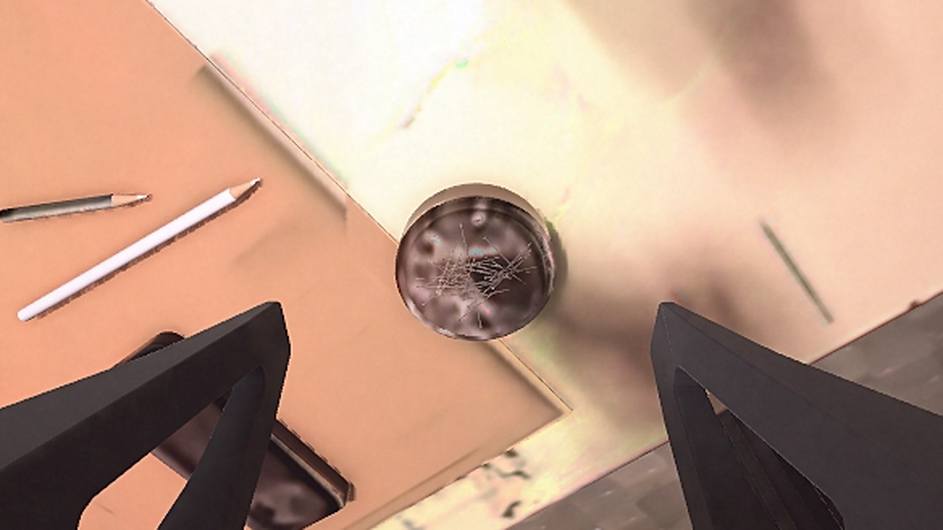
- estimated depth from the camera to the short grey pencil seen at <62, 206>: 0.28 meters.
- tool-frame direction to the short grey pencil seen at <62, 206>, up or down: Down.
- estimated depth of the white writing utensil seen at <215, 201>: 0.28 meters.
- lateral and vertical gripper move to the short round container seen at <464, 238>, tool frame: 0.01 meters to the left, 0.06 meters down.
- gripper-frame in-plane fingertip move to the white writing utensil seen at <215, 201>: 0.13 meters to the left, 0.05 meters down.
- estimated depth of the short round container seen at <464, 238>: 0.27 meters.
